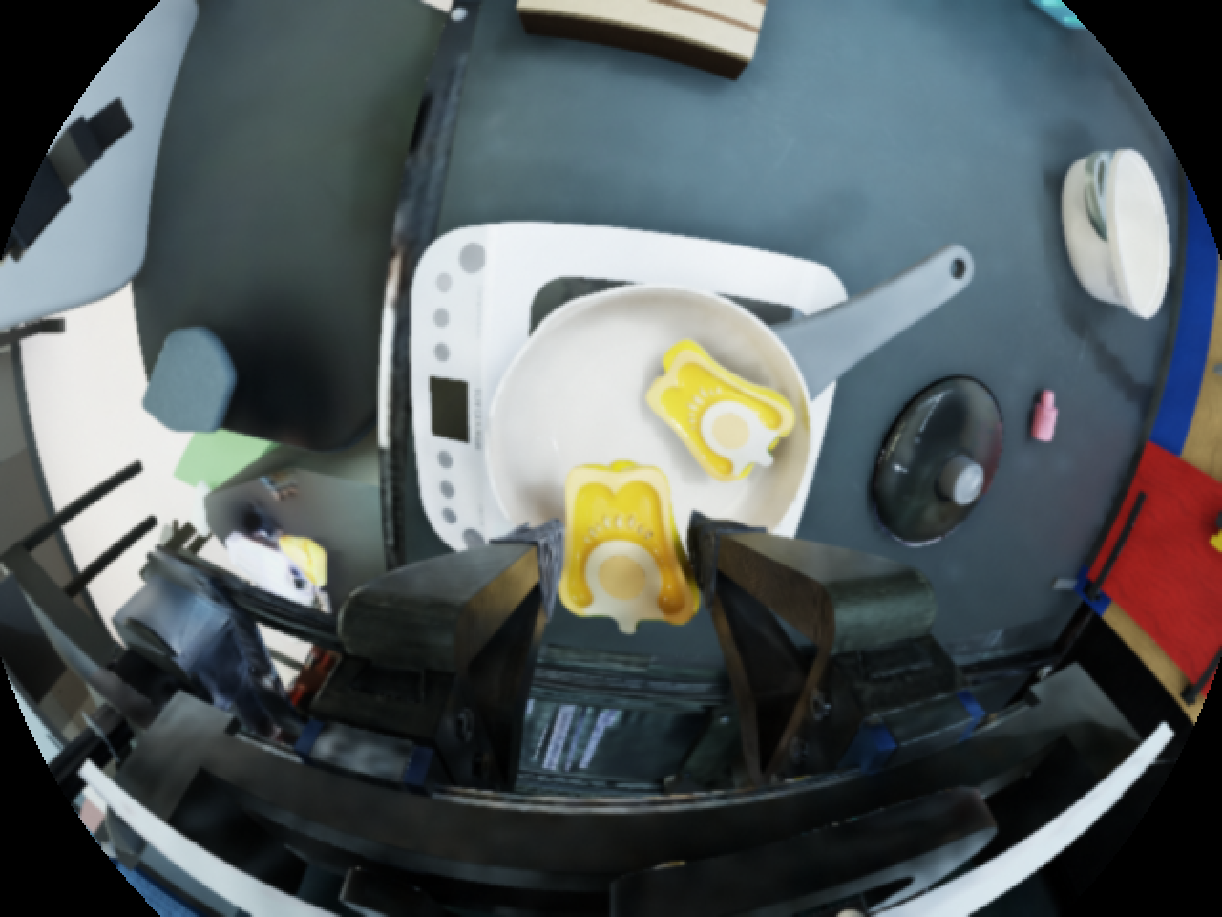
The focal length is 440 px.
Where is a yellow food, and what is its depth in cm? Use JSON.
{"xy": [728, 415], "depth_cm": 14.9}
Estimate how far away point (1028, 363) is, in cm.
19.7
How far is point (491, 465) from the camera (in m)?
0.15
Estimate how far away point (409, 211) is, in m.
0.17
